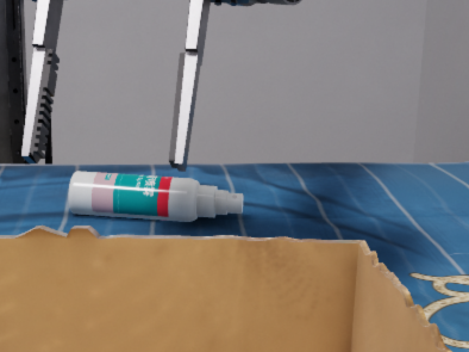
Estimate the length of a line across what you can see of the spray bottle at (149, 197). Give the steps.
Real size ≈ 9.9 cm
Endpoints: (69, 192), (196, 200)
Size in the image = sqrt((196 - 69)^2 + (200 - 192)^2) = 127 px
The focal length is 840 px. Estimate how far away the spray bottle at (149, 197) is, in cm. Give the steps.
Depth = focal length * real size / size in the image = 840 * 9.9 / 127 = 65.5 cm
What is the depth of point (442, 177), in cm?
77.2
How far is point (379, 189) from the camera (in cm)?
73.6
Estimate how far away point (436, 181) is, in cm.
75.8
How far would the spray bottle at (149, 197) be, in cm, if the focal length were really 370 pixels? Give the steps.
Depth = focal length * real size / size in the image = 370 * 9.9 / 127 = 28.8 cm
